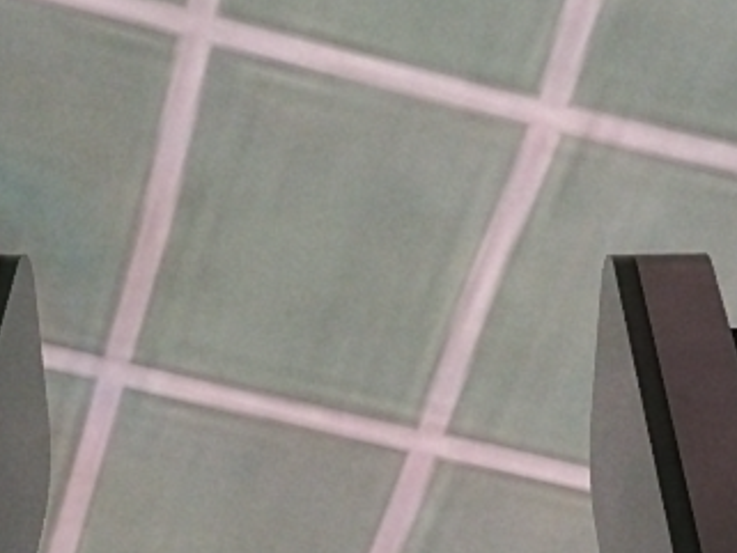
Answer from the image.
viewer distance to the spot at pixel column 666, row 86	21.9 cm.
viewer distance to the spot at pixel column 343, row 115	22.2 cm.
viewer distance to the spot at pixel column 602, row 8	21.4 cm.
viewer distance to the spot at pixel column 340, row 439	24.8 cm.
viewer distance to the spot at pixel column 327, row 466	25.0 cm.
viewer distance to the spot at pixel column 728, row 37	21.6 cm.
